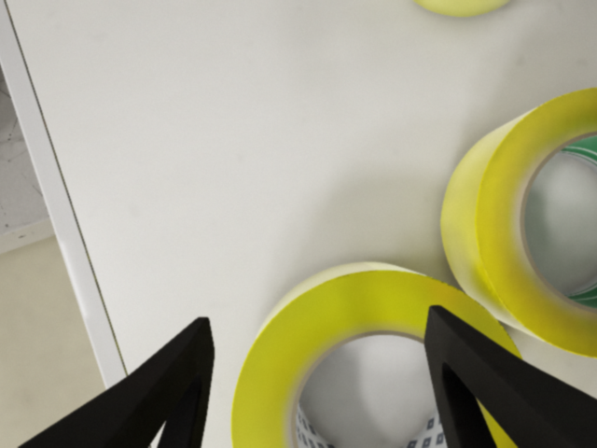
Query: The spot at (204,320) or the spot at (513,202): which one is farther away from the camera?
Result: In this photo, of the spot at (204,320) and the spot at (513,202), the more distant one is the spot at (513,202).
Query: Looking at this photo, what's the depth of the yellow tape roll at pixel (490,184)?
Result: The depth of the yellow tape roll at pixel (490,184) is 17.6 cm.
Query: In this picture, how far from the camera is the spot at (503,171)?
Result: As far as I can tell, the spot at (503,171) is 17.6 cm from the camera.
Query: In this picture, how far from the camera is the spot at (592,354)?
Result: Along the camera's viewing axis, the spot at (592,354) is 17.4 cm out.
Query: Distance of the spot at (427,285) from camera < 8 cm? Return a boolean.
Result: False
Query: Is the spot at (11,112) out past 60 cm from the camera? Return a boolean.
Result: True
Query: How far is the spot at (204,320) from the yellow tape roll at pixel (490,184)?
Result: The distance separating the spot at (204,320) and the yellow tape roll at pixel (490,184) is roughly 13.5 cm.
